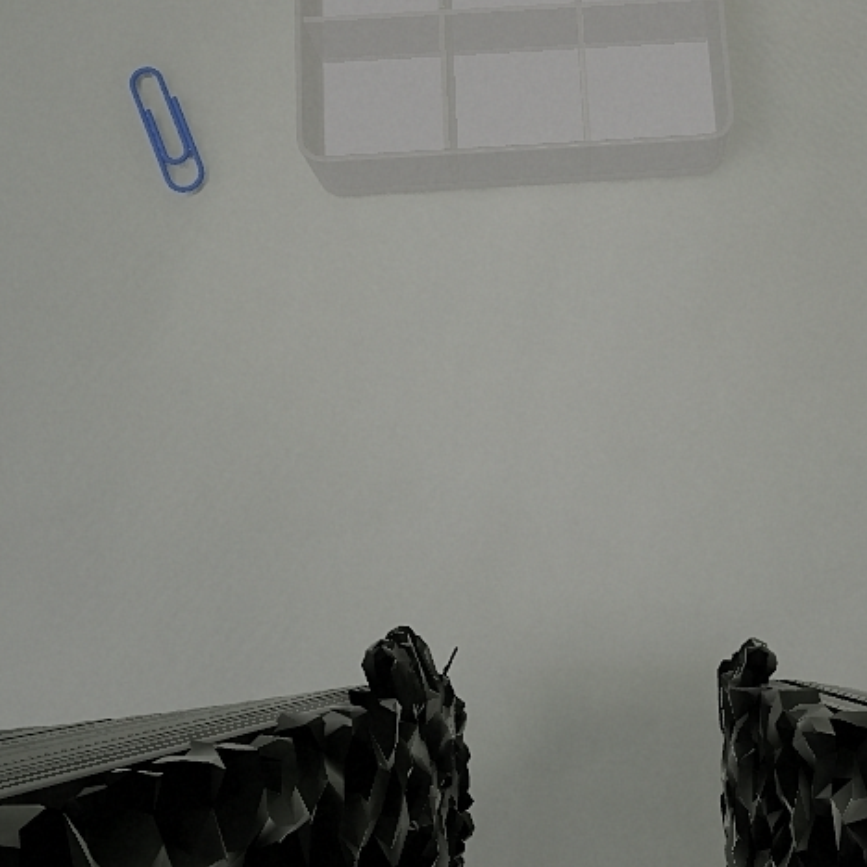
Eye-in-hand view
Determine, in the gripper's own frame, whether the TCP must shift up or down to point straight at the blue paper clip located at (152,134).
up
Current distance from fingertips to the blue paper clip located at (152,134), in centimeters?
roughly 19.5cm
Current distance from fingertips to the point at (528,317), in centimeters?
roughly 15.8cm
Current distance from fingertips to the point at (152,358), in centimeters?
roughly 17.5cm
